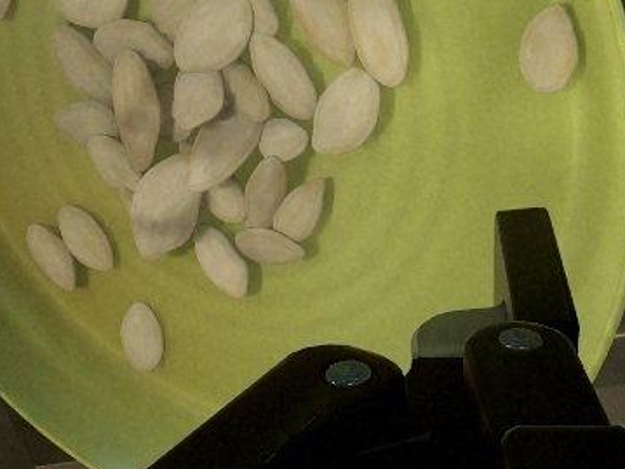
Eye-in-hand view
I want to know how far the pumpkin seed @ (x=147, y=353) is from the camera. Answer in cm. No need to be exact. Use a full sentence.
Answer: The estimated depth of the pumpkin seed @ (x=147, y=353) from the camera is 28cm.
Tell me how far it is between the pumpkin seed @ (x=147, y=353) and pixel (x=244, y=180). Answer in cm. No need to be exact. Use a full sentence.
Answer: distance from the pumpkin seed @ (x=147, y=353) to pixel (x=244, y=180) is roughly 6cm
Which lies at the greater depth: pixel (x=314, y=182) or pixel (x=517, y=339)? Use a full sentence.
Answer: Between pixel (x=517, y=339) and pixel (x=314, y=182), the one that lies farther from the camera is pixel (x=314, y=182).
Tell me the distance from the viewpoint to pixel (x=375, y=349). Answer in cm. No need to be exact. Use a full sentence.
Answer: Pixel (x=375, y=349) appears at a camera distance of 24cm.
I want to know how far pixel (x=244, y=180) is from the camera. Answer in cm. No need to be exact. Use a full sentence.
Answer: The camera sees pixel (x=244, y=180) at a depth of 25cm.
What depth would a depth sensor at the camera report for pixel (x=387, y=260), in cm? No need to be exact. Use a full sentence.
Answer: The distance between the lens and pixel (x=387, y=260) is 23cm.
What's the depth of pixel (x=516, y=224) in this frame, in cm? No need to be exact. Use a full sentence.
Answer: From where the picture was taken, pixel (x=516, y=224) is about 16cm away.
